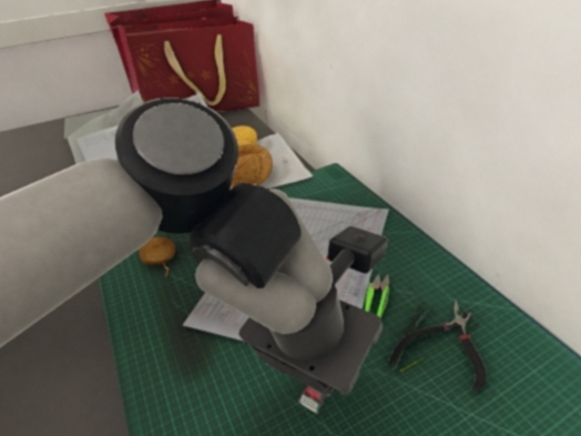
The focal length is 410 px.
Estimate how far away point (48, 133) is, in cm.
99.7
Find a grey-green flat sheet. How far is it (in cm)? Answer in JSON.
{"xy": [116, 117], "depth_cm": 95.2}
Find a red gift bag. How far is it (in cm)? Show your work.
Position in the image: (170, 69)
Edge pixels: (128, 72), (255, 61)
Apparent span = sqrt((255 - 128)^2 + (72 - 61)^2) = 127 px
True span ≈ 29.5 cm
Distance = focal length * true span / apparent span = 410 * 29.5 / 127 = 95.2 cm
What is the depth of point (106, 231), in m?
0.200
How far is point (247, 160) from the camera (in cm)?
74.0
